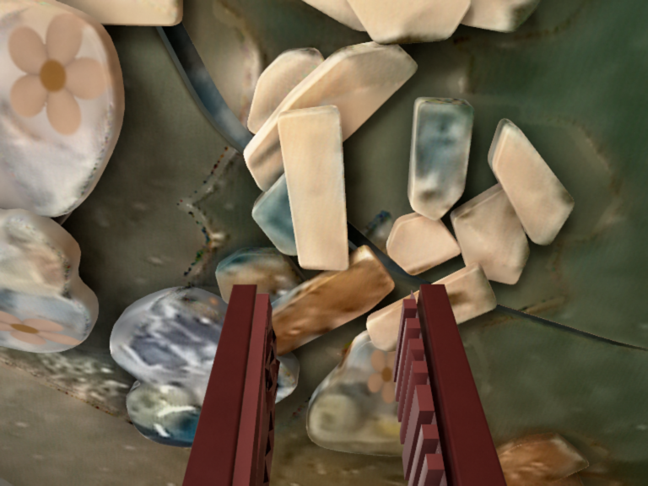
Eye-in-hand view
* **the spot at pixel (96, 105) left-right relation to gripper:** left
* **jaw tips to the cream rectangular slab at (310, 149) forward along the gripper's axis:** 4 cm
* **required lateral move for the spot at pixel (550, 159):** right
* **distance from fingertips to the spot at pixel (343, 93):** 5 cm
